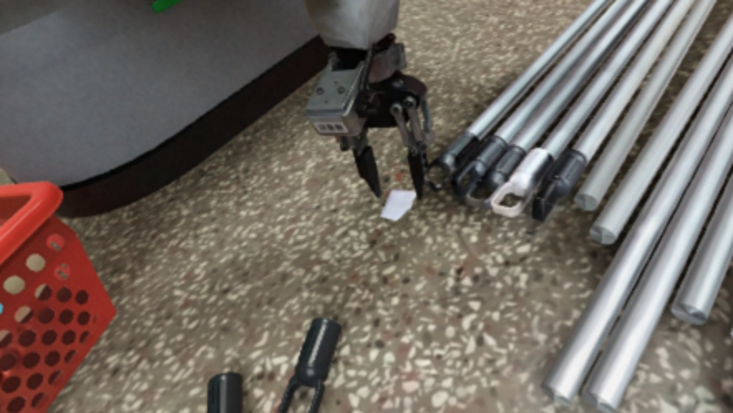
Input: Please verify whether the lens is less than 20 cm from the surface at (35,264). Return a boolean.
Output: false
Input: Which is further off, the surface at (300,63) or the surface at (63,120)?
Output: The more distant is the surface at (300,63).
Input: Checking: how far is the capped gray pole at (498,176) from my camera right now (centimetres)?
Output: Its depth is about 38.9 cm.
Input: Could you estimate how far the surface at (92,296) is from the camera (centimetres)?
Output: Approximately 41.5 cm.
Input: Please report the distance between the lens and the surface at (193,103). Answer in centimetres.
Output: 48.4 cm.
